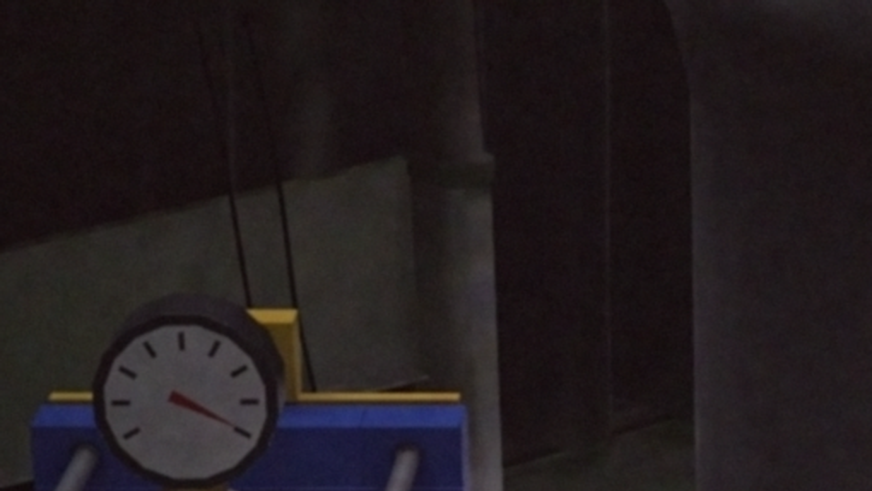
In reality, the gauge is 4 cm wide.
